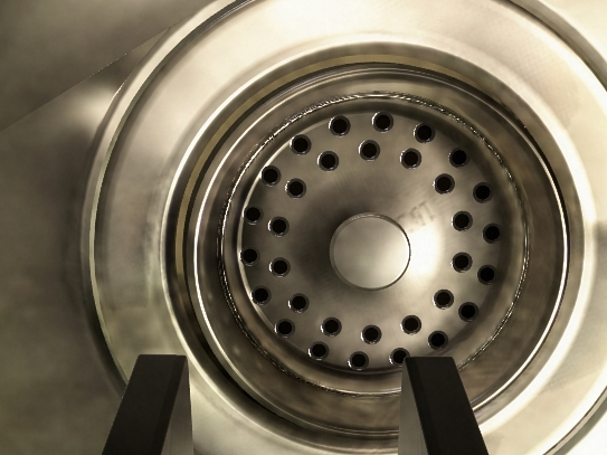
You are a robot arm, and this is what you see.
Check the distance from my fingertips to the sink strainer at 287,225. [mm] Approximately 87 mm
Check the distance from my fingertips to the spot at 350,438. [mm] Approximately 69 mm
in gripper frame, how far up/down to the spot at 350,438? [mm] 40 mm down
